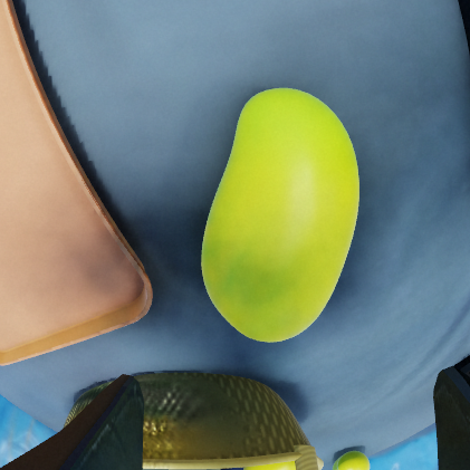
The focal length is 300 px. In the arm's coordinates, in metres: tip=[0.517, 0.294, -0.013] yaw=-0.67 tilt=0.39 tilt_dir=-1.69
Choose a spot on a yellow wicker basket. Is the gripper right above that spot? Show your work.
Yellow wicker basket: pixel (235, 432)
Going straight down, the gripper lands at: (264, 309)
Error right in the picture ≈ -0.024 m
Error up in the picture ≈ -0.122 m
Picture right, in the arm's axes = (cos(yaw), sin(yaw)) = (cos(-0.67), sin(-0.67)) = (0.784, -0.621)
Picture up, in the arm's axes = (-sin(yaw), cos(yaw)) = (0.621, 0.784)
Move = error right × picture right + error up × picture up = -0.024 × (0.784, -0.621) + (-0.122) × (0.621, 0.784) = (-0.095, -0.081) m
Target = tip + move = (0.517, 0.294) + (-0.095, -0.081) = (0.422, 0.213) m
Distance to move = √((-0.095)² + (-0.081)²) = 0.125 m
Lined up (within 0.02 m)? 0.125 ≥ 0.02, so no
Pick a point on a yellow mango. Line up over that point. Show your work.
Yellow mango: pixel (285, 159)
Going straight down, the gripper lands at: (264, 309)
Error right in the picture ≈ 0.009 m
Error up in the picture ≈ 0.056 m
Picture right, in the arm's axes = (cos(yaw), sin(yaw)) = (cos(-0.67), sin(-0.67)) = (0.784, -0.621)
Picture up, in the arm's axes = (-sin(yaw), cos(yaw)) = (0.621, 0.784)
Move = error right × picture right + error up × picture up = 0.009 × (0.784, -0.621) + 0.056 × (0.621, 0.784) = (0.042, 0.038) m
Target = tip + move = (0.517, 0.294) + (0.042, 0.038) = (0.559, 0.332) m
Distance to move = √(0.042² + 0.038²) = 0.057 m
Lined up to begin with (within 0.02 m)? 0.057 ≥ 0.02, so no
